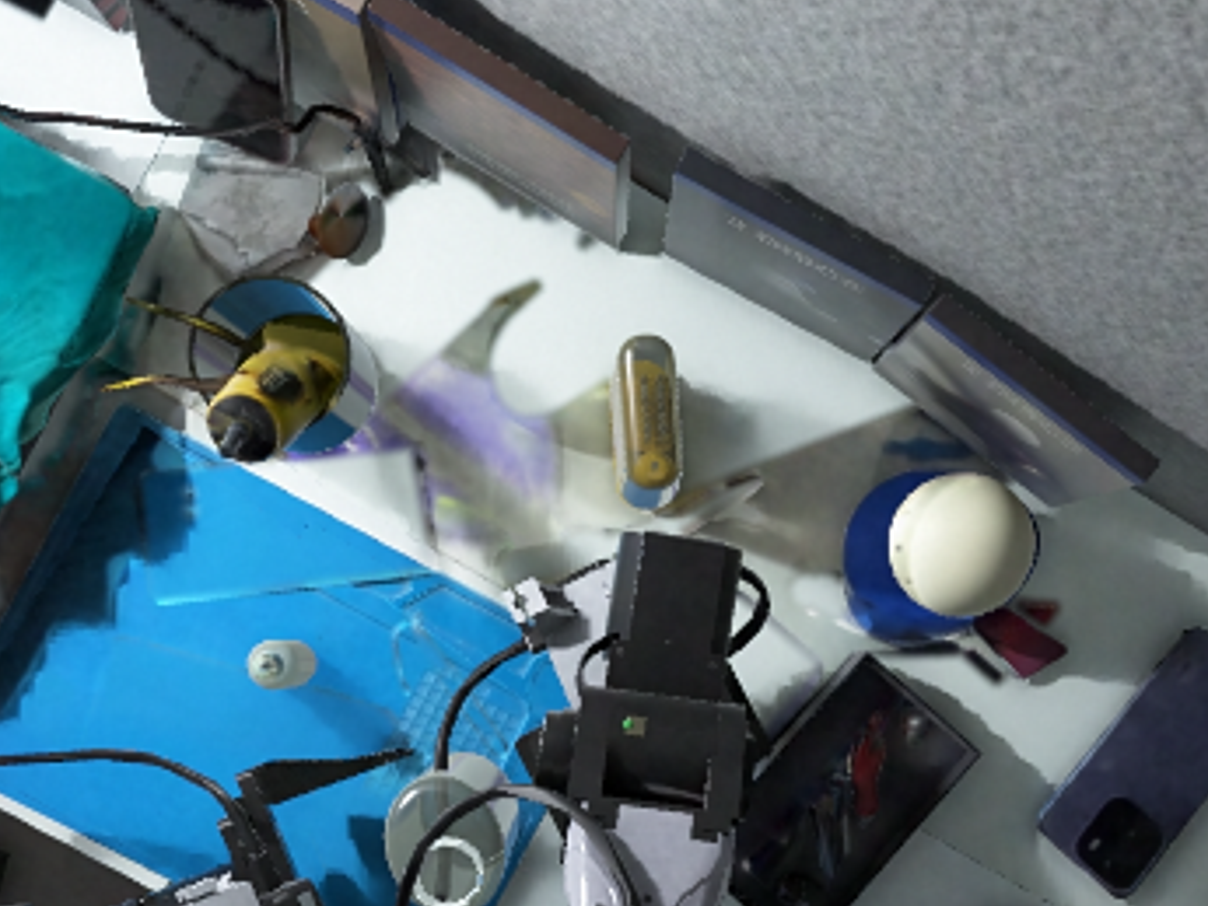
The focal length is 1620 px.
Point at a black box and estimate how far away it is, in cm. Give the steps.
Position in the image: (786, 827)
Edges: (743, 905), (921, 699)
Apparent size = sqrt((921 - 743)^2 + (905 - 699)^2) = 272 px
Real size ≈ 15.9 cm
Depth = focal length * real size / apparent size = 1620 * 15.9 / 272 = 94.7 cm
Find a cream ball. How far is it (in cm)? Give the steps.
Position in the image: (971, 529)
Edges: (890, 543), (1036, 543)
Apparent size = 1036 - 890 = 146 px
Real size ≈ 7.9 cm
Depth = focal length * real size / apparent size = 1620 * 7.9 / 146 = 87.7 cm
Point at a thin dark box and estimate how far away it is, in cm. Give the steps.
Position in the image: (817, 257)
Edges: (672, 198), (905, 325)
Apparent size = sqrt((905 - 672)^2 + (325 - 198)^2) = 265 px
Real size ≈ 13.2 cm
Depth = focal length * real size / apparent size = 1620 * 13.2 / 265 = 80.7 cm
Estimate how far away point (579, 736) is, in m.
0.63
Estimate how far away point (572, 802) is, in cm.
61.1
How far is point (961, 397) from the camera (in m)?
0.87
